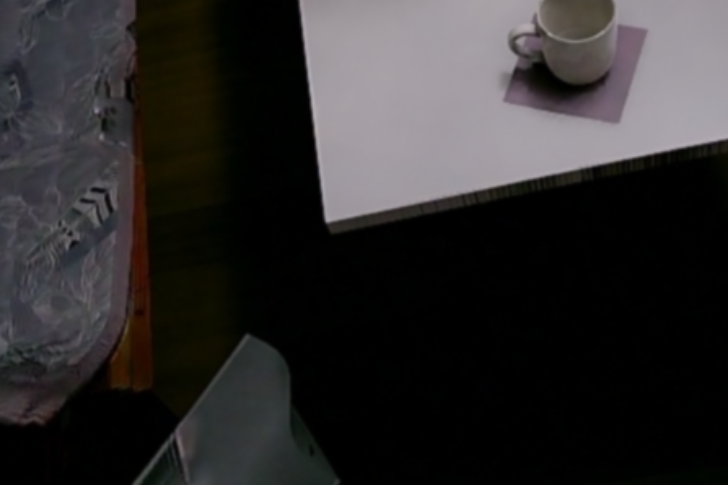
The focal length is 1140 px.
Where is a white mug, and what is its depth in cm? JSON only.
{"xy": [587, 52], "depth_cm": 111.0}
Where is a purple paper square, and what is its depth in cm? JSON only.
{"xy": [549, 96], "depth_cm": 116.9}
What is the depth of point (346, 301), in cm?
192.1
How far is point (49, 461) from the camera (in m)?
1.908
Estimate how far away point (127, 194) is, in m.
1.600
